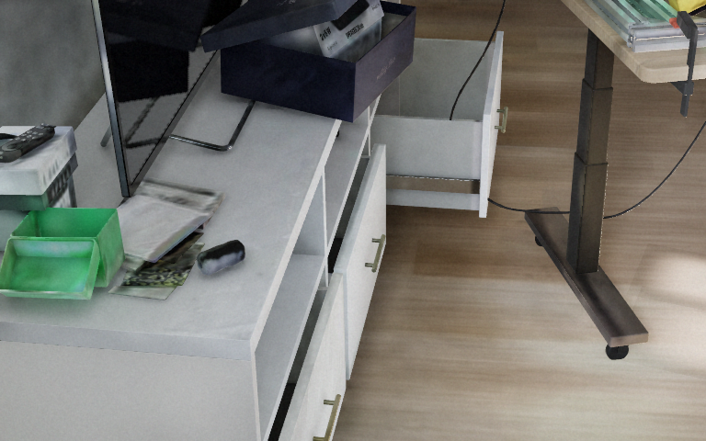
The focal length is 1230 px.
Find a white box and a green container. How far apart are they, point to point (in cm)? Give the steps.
White box: pixel (24, 192), depth ≈ 176.3 cm
Green container: pixel (85, 243), depth ≈ 169.9 cm
Gap across the image ≈ 12.4 cm
Depth gap = 176.3 - 169.9 = 6.4 cm
Distance = √(gap across the image² + depth gap²) = √(12.4² + 6.4²) = 14.0 cm
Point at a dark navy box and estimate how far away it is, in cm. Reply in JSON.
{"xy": [317, 80], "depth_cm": 219.3}
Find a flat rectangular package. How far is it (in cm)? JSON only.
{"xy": [170, 220], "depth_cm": 188.5}
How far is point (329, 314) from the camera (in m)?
2.097
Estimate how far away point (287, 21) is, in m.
2.173
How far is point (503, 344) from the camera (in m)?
2.648
